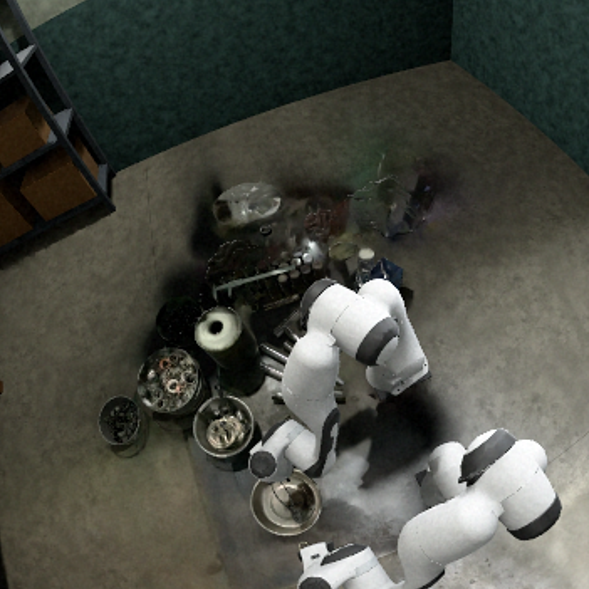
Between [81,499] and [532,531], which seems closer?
[532,531]

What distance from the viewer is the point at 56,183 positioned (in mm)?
1806

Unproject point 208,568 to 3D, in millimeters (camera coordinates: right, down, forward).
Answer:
(-299, 964, 1105)

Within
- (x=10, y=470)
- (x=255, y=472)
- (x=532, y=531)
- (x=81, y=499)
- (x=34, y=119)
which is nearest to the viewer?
(x=532, y=531)

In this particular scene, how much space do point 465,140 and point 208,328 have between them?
1648mm

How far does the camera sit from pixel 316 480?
1.213 m

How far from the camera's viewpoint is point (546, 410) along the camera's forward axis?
1.150 m

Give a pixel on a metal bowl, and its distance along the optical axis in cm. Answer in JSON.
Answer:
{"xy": [284, 526], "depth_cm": 114.8}

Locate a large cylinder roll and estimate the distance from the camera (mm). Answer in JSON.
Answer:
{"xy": [224, 348], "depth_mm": 1282}

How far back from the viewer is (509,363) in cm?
126.8

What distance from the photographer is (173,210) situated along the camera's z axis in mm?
1967

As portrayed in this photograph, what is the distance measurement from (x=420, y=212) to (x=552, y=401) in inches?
39.45

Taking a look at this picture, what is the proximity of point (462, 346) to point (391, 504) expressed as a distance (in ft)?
2.038

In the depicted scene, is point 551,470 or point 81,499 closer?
point 551,470

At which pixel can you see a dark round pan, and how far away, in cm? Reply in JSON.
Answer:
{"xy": [163, 309], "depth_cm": 157.6}

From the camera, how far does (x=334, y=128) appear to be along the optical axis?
6.794ft

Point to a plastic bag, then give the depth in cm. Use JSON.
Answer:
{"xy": [234, 213], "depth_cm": 177.3}

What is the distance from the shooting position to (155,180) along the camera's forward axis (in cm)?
213.3

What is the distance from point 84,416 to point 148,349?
1.409 ft

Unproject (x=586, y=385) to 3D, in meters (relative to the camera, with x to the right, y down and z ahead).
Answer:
(1.091, 0.373, 1.147)

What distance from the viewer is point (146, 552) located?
1152 millimetres
